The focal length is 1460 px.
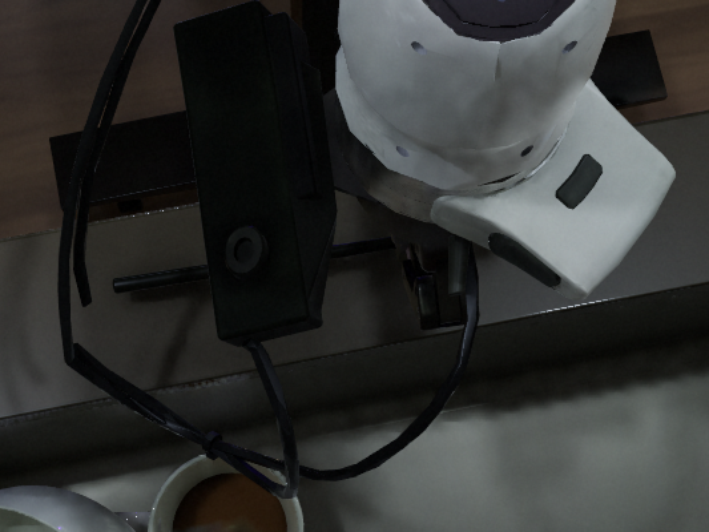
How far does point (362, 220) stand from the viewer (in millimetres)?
772

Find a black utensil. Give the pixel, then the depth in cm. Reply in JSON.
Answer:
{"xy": [141, 282], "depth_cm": 73.4}

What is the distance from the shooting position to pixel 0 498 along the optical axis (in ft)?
2.612

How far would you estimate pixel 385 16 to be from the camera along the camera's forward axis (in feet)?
1.386

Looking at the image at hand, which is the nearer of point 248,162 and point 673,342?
point 248,162

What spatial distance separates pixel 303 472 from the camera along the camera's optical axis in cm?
63.0

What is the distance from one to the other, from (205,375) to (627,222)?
0.281m

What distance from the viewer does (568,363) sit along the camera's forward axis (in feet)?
3.051

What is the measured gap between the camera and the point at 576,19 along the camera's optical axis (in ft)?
1.359

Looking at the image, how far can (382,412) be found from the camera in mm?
925

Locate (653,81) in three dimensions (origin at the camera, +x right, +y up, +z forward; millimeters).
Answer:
(344, 212, 1679)

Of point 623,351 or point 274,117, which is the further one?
point 623,351

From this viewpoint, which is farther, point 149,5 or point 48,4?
point 48,4

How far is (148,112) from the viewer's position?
5.773ft

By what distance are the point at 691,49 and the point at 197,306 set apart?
3.917ft

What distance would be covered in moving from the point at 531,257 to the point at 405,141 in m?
0.072

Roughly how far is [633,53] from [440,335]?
100.7cm

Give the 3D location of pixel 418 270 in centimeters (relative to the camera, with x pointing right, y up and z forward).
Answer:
(3.0, -0.2, 69.1)
